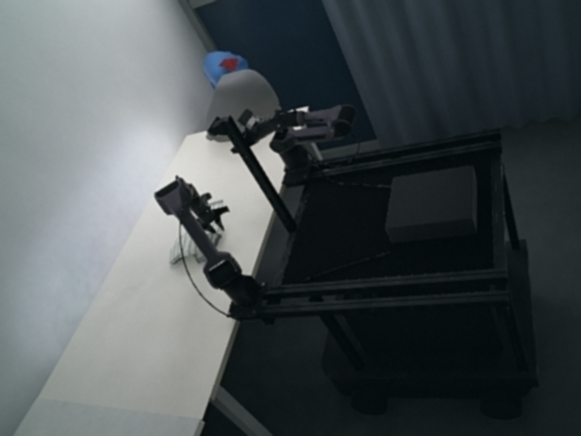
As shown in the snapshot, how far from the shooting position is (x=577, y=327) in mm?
1927

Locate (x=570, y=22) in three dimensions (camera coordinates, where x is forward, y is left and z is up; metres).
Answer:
(2.346, -1.302, 0.909)

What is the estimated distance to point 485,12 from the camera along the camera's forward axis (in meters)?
2.42

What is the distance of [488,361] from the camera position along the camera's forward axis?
5.670ft

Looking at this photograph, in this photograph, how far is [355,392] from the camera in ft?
6.58

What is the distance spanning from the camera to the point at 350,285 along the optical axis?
1.54m

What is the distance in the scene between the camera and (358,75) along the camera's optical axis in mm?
2823

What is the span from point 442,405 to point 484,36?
1732 mm

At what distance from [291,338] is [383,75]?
57.18 inches

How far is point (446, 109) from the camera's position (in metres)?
2.80

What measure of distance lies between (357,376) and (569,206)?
128.8cm

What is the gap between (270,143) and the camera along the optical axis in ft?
6.30

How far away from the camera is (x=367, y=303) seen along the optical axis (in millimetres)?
1463

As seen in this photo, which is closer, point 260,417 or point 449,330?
point 449,330

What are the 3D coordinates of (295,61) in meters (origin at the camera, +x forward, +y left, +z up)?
(2.956, -0.027, 0.889)

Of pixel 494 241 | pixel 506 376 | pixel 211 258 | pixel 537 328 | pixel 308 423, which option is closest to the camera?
pixel 494 241

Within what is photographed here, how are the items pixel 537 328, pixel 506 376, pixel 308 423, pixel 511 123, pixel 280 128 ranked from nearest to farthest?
1. pixel 506 376
2. pixel 280 128
3. pixel 537 328
4. pixel 308 423
5. pixel 511 123

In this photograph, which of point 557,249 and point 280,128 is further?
point 557,249

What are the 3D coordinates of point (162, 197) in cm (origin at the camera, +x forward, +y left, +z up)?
(155.3, 37.3, 6.1)

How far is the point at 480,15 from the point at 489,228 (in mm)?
1407

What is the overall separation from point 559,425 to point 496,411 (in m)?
0.21

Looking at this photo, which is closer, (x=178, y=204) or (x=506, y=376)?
(x=178, y=204)

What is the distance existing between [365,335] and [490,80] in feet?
5.19
